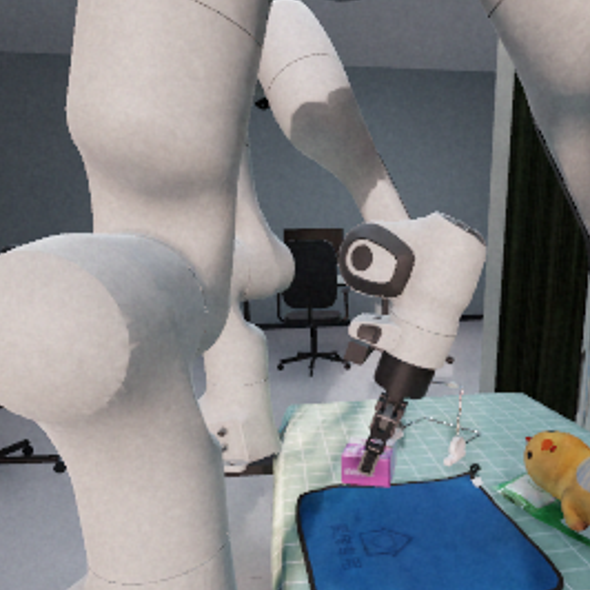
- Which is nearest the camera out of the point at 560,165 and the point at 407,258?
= point at 560,165
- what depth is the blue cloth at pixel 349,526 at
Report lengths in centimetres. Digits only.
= 64.0
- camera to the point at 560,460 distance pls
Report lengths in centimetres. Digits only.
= 61.5
